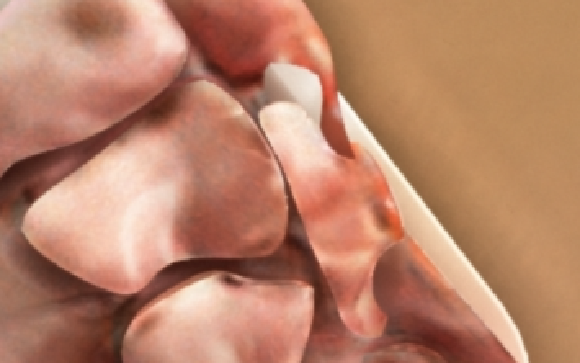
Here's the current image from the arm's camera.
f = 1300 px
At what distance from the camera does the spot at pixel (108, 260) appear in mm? That's 239 millimetres.
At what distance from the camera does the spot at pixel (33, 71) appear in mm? That's 250 millimetres.
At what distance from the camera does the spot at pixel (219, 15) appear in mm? That's 253 millimetres.
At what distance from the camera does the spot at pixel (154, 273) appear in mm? That's 245 millimetres.
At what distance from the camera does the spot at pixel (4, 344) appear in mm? That's 246 millimetres.
